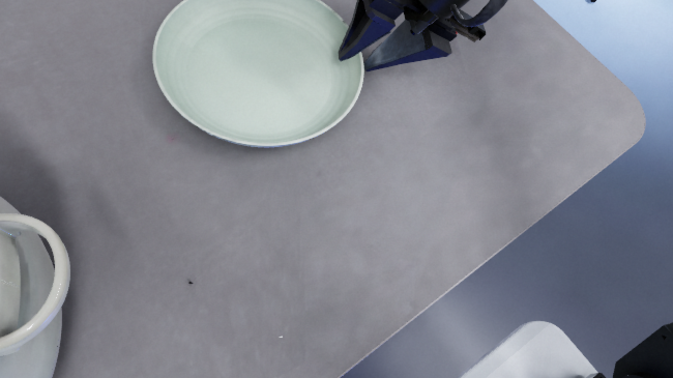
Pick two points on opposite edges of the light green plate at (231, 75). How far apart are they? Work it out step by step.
Actual size ≈ 19.8 cm
Edges: (153, 63), (363, 63)
Apparent size = 363 − 153 = 210 px
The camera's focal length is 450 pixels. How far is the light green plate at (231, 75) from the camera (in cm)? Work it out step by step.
Depth = focal length × actual size / apparent size = 450 × 19.8 / 210 = 42.4 cm
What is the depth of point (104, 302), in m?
0.341
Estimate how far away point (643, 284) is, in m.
1.265
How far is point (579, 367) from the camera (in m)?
0.362
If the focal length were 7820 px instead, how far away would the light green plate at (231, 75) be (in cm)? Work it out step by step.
Depth = focal length × actual size / apparent size = 7820 × 19.8 / 210 = 737.3 cm
